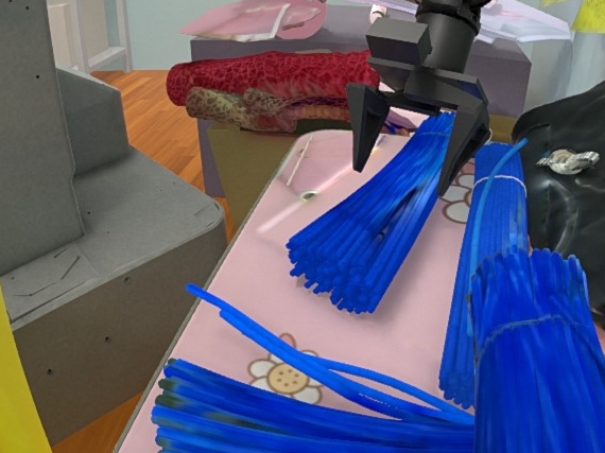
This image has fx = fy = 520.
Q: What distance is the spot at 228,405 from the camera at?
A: Roughly 24.9 cm
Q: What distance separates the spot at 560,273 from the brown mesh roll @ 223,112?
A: Roughly 67.5 cm
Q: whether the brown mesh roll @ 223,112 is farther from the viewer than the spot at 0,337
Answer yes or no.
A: Yes
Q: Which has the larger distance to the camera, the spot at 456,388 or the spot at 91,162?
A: The spot at 91,162
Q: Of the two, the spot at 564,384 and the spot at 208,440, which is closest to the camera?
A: The spot at 564,384
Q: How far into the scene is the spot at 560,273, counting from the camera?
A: Roughly 25.2 cm
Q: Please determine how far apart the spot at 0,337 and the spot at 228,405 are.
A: Roughly 20.4 cm
